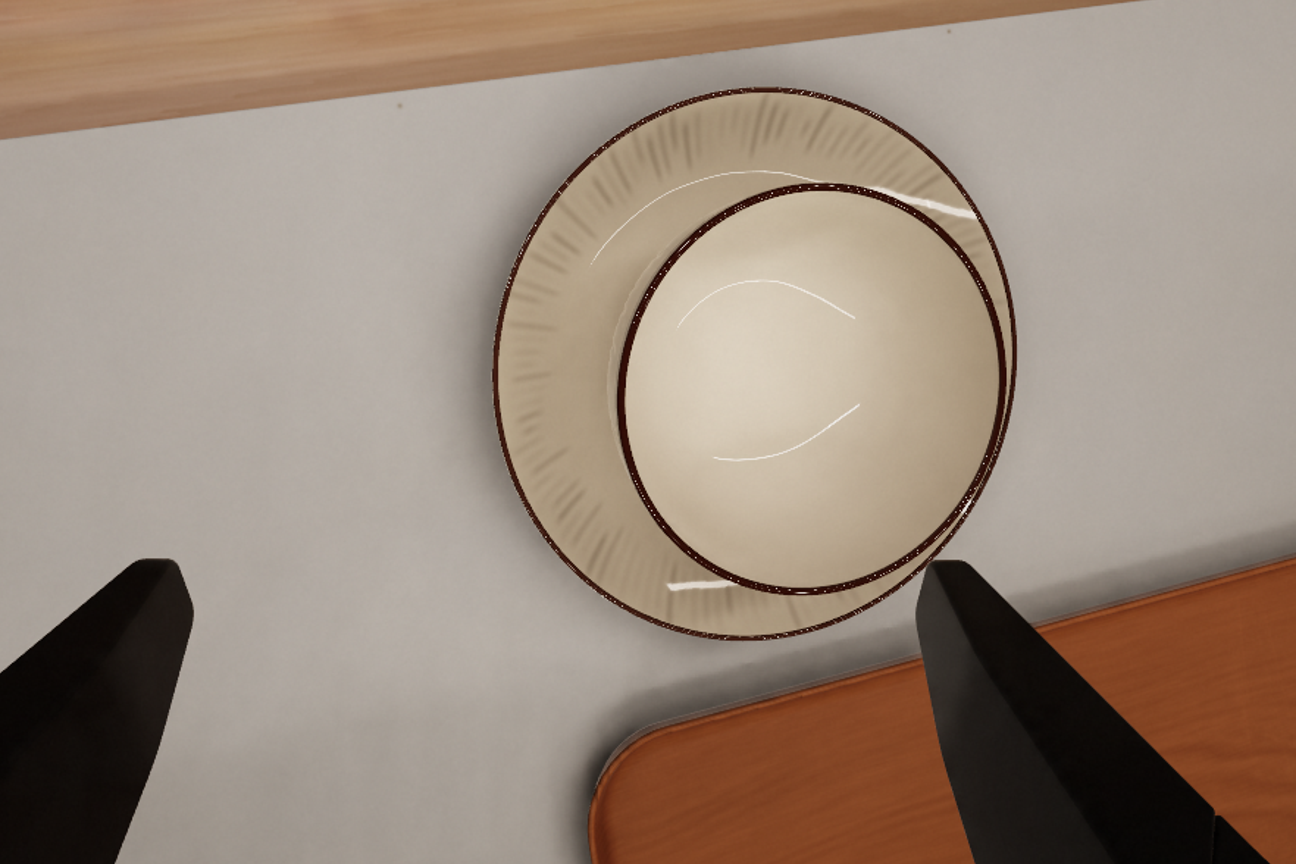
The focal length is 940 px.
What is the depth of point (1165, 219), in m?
0.370
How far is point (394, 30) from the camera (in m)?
0.322
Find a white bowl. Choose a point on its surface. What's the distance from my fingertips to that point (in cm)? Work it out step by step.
Where the fingertips would meet: at (553, 589), depth ~ 11.0 cm
White bowl: at (736, 437), depth ~ 31.7 cm
Forward = object depth - fingertip depth = 31.7 - 11.0 = 20.7 cm
Right of the fingertips ~ 4.8 cm
Down from the fingertips ~ 1.2 cm
Straight-line distance = sqrt(forward**2 + right**2 + down**2) = sqrt(20.7**2 + 4.8**2 + 1.2**2) = 21.3 cm
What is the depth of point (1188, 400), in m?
0.378
